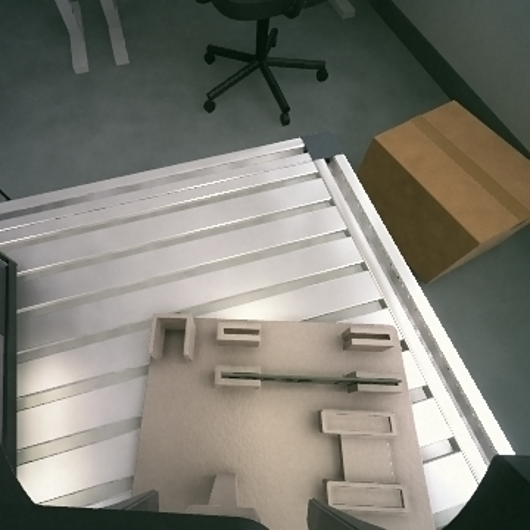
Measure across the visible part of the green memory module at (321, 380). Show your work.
Real span: about 13.3 cm
Edge pixels: (222, 376), (395, 383)
Span in pixels = sqrt((395 - 222)^2 + (383 - 376)^2) = 173 px
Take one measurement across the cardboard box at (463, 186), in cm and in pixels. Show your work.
Real span: about 49.4 cm
Edge pixels: (422, 115), (497, 245)
Span in pixels = sqrt((497 - 422)^2 + (245 - 115)^2) = 150 px
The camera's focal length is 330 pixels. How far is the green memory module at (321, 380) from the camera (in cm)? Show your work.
Depth = focal length * real span / span in pixels = 330 * 13.3 / 173 = 25.4 cm
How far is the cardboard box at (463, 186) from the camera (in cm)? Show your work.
Depth = focal length * real span / span in pixels = 330 * 49.4 / 150 = 108.7 cm
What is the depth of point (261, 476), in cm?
24.4
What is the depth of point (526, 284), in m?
1.145
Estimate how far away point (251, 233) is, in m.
0.342
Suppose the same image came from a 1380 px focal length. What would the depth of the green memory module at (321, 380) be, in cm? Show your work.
Depth = focal length * real span / span in pixels = 1380 * 13.3 / 173 = 106.1 cm
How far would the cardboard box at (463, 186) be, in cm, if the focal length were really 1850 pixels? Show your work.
Depth = focal length * real span / span in pixels = 1850 * 49.4 / 150 = 609.3 cm
